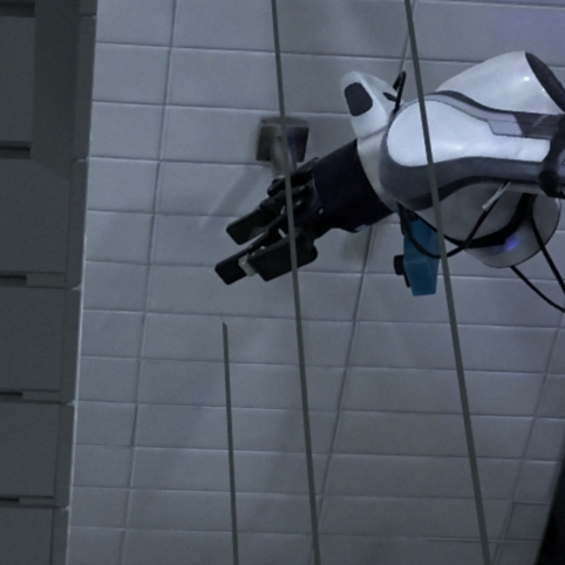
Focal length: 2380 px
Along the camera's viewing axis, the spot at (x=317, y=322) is 260 cm out.
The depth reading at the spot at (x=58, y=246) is 101 cm.
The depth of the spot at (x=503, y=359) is 265 cm.
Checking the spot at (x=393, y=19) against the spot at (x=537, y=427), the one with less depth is the spot at (x=393, y=19).
